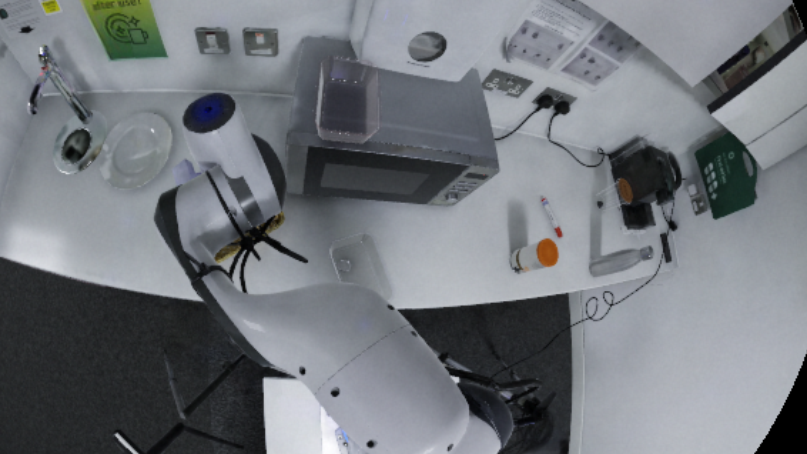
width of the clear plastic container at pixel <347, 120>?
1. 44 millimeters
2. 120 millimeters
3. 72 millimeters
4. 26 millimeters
2. 120 millimeters
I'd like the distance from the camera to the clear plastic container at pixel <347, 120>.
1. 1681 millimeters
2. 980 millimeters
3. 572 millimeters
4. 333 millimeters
3. 572 millimeters
